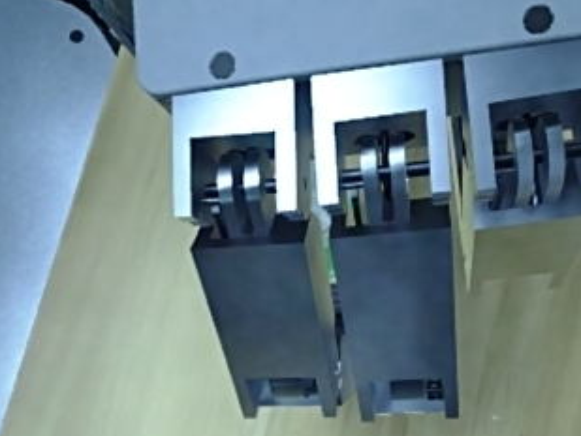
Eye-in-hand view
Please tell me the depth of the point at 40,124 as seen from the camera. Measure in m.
roughly 0.601 m

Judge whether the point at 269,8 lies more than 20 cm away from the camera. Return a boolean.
false

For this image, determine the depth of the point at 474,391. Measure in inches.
roughly 10.6 in

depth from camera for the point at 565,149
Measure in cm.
roughly 13.2 cm

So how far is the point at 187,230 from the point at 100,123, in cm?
roughly 6.1 cm

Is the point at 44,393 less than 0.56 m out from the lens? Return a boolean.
true

